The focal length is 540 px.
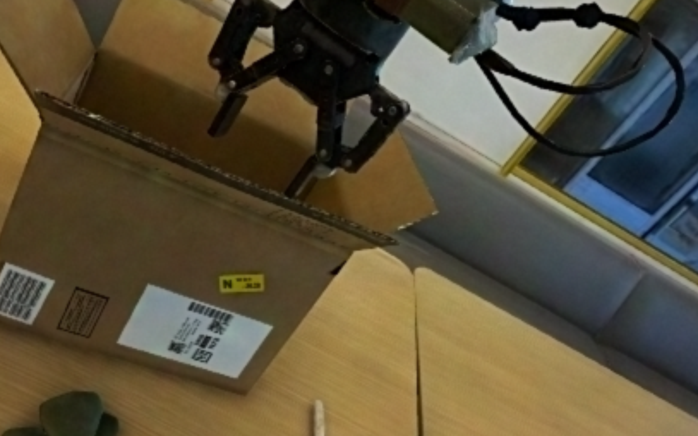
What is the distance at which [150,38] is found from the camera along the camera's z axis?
656 mm

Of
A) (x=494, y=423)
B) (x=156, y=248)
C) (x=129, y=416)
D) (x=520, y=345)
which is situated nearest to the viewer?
(x=156, y=248)

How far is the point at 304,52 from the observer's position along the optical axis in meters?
0.352

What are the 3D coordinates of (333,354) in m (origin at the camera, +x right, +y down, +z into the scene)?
(-0.025, 0.210, 0.862)

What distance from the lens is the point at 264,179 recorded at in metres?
0.761

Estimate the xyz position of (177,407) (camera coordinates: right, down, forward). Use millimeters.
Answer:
(-202, 221, 646)

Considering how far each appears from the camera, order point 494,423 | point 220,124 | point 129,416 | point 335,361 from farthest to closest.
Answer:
point 494,423, point 335,361, point 129,416, point 220,124

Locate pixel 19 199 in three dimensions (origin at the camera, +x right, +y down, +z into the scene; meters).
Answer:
(-0.317, -0.018, 0.512)

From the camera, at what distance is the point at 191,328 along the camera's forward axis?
2.073 ft

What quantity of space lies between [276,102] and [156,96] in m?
0.154

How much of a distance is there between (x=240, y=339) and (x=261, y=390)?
11.9 cm

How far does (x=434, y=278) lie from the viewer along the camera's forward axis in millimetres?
1220

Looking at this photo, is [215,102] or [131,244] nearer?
[131,244]

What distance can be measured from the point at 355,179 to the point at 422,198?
0.368ft

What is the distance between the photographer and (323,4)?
32.2cm

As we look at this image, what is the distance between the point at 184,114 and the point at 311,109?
17.0 cm

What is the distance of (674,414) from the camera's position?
135.1cm

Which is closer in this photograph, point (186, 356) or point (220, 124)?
point (220, 124)

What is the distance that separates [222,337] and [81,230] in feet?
0.668

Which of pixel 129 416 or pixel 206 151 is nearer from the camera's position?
pixel 129 416

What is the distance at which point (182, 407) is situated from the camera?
0.650 meters

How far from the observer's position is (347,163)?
1.215 feet

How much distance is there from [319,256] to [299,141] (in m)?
0.207
